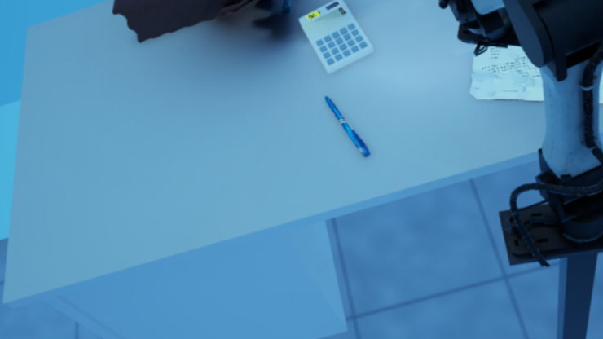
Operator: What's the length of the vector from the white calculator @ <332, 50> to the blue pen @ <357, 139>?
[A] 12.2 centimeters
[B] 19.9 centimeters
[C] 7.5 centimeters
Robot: B
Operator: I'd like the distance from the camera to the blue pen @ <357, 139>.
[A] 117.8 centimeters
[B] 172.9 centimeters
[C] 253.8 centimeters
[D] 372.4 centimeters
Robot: A
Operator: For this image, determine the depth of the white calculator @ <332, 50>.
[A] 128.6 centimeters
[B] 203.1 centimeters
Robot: A
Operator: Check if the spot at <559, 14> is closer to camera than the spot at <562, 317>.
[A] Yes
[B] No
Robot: A
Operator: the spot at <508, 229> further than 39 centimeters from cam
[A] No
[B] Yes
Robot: B
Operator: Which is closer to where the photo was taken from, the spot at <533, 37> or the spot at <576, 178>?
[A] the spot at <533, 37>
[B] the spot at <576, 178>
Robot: A
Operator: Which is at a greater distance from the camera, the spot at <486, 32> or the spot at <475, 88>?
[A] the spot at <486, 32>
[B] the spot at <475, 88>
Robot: B
